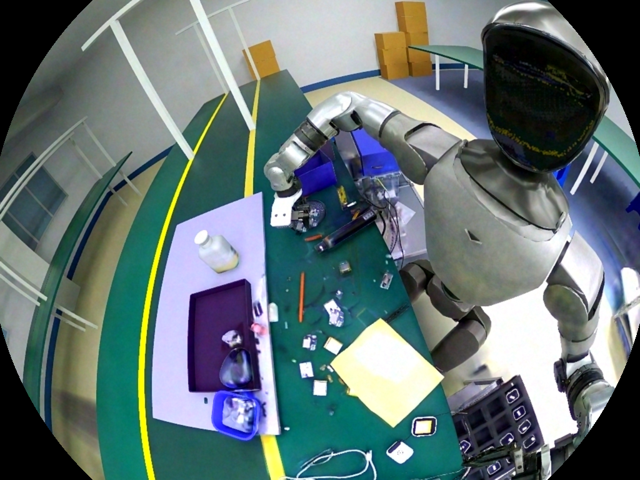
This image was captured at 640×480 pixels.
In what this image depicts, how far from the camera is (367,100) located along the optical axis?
332mm

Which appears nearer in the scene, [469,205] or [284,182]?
[469,205]

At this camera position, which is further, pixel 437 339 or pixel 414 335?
pixel 437 339

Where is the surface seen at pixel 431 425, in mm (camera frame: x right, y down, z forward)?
(213, 356, 296)

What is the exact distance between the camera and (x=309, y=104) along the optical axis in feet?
4.162

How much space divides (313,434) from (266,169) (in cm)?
56.1

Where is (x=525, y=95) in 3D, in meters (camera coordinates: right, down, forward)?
(0.152, -0.107, 0.094)

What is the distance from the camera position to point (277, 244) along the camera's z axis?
65.6 cm

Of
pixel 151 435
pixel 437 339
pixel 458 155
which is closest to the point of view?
pixel 458 155

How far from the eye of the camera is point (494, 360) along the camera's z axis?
848 mm

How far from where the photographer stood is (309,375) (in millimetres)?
420

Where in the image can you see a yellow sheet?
(379, 362)

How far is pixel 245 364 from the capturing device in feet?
1.410

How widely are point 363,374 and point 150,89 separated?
1.592 metres

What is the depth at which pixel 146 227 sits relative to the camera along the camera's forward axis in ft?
3.100

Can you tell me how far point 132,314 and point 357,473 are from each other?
89.4 centimetres

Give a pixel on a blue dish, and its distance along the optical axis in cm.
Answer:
(220, 405), 38.2 cm

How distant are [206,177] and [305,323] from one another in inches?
35.98

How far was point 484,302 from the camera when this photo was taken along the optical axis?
30.3 centimetres
